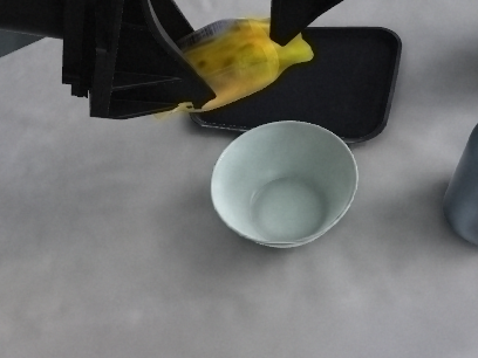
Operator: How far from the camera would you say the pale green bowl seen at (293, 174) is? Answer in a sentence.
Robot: The estimated depth of the pale green bowl seen at (293, 174) from the camera is 390 mm.
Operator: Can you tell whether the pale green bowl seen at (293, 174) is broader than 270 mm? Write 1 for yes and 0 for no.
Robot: 0
